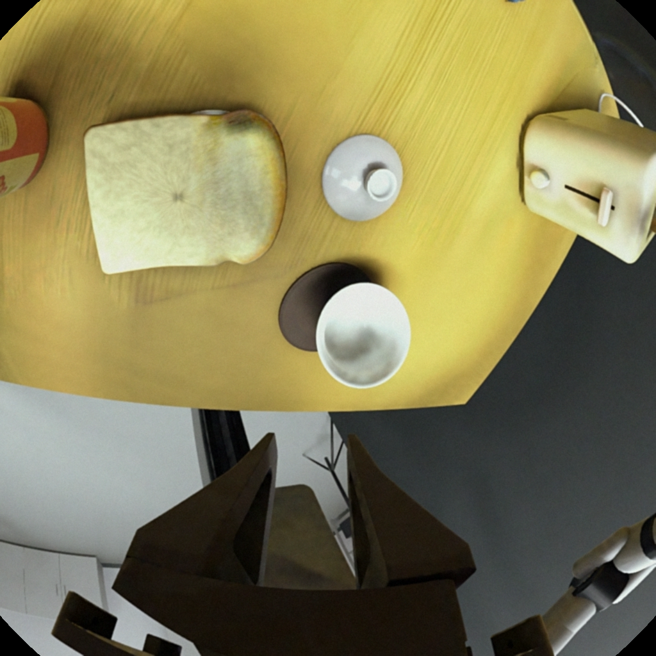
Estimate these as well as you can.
Looking at this photo, what's the depth of the cream toaster at [596, 157]? I need it in cm. Leave out the unit.
17
what's the gap in depth from the spot at pixel [88, 296] to the spot at pixel [108, 350]
I need it in cm. Leave out the unit.
3
distance from camera to the bread slice at [147, 164]? I need it in cm. Leave out the unit.
13
how far away is the spot at pixel [41, 358] from the camera in this shot
I need it in cm. Leave out the unit.
18
What's the depth to the white teacup lid at [361, 164]? I need it in cm. Leave out the unit.
20
What's the depth of the spot at pixel [178, 524] in this frame? I need it in cm. Leave out the unit.
5
More than 61cm between the camera and the spot at pixel [344, 364]?
No
